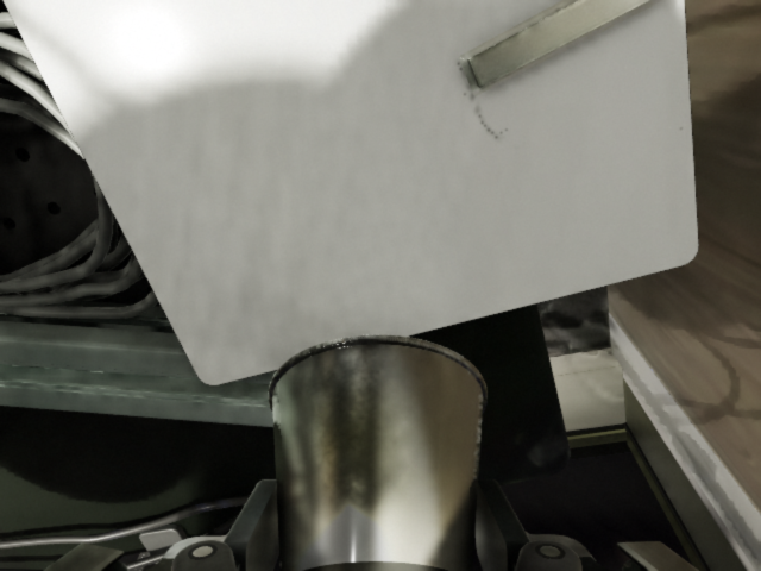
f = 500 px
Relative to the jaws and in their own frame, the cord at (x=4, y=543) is 9.6 in left, 4.1 in down and 6.8 in forward.
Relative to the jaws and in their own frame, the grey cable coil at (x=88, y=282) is 5.1 in left, 2.6 in up and 3.0 in forward.
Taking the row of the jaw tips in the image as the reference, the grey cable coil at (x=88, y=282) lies above it.
